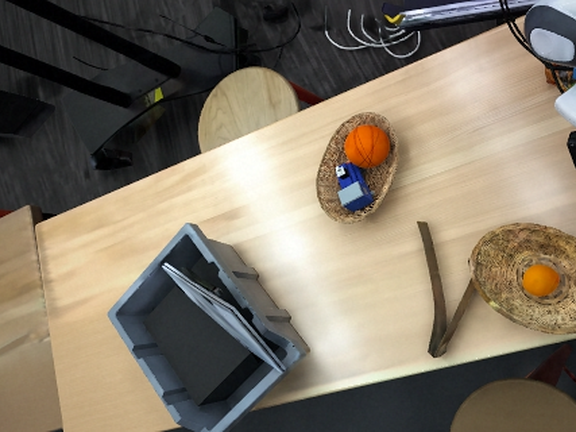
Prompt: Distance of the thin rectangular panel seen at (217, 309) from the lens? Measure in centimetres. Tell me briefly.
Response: Maybe 126 cm.

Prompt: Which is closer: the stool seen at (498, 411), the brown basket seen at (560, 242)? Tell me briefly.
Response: The closer one is the brown basket.

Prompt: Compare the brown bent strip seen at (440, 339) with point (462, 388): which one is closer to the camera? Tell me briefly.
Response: The brown bent strip seen at (440, 339) sits closer.

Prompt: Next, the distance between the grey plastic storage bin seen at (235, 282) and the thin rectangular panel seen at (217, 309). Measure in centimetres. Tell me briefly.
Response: Estimated: 9 cm.

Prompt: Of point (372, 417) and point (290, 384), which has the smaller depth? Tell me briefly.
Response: Point (290, 384) is in front.

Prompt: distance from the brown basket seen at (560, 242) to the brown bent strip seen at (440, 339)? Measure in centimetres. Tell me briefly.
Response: approx 28 cm

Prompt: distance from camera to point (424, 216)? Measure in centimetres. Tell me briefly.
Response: Depth: 134 cm.

